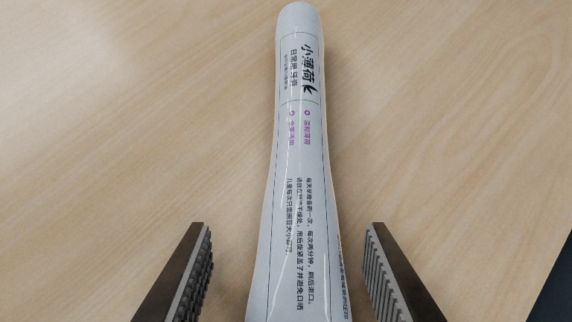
The white toothpaste tube at (293, 247) sits 136 mm from the camera.
Of the pair the spot at (94, 256) and the spot at (539, 16), the one farther out is the spot at (539, 16).
The segment joining the white toothpaste tube at (293, 247) and the spot at (475, 67) has a length of 170 mm.
Comparing how far the spot at (475, 67) and the spot at (144, 319) are from the camera, the nearer is the spot at (144, 319).
In this image, the depth of the spot at (164, 276) is roughly 112 mm.
